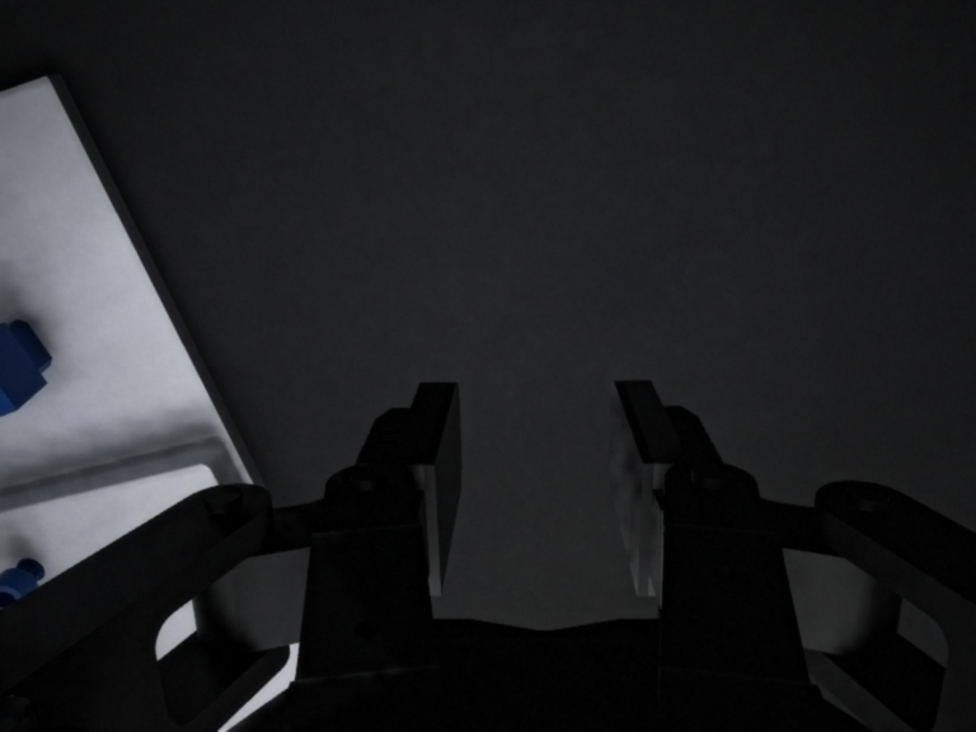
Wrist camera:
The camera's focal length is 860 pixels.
Point [572, 107], left of the hand or right of it?
Answer: Right.
left/right + up/down from the gripper axis to point [601, 98]
Answer: Right by 1.7 cm / up by 5.6 cm.
Which horizontal and vertical shift centers the end effector on point [966, 266]?
Answer: Right by 11.8 cm / up by 1.3 cm.
how far forward along the gripper's axis is point [966, 266] relative to the finger tips
Answer: Approx. 9.1 cm.
What's the distance to point [601, 98] from the camera position?
Answer: Approx. 22.0 cm.
How far ahead of the fingertips is point [572, 107], measured along the gripper's pointing direction?
Answer: Approx. 9.0 cm.
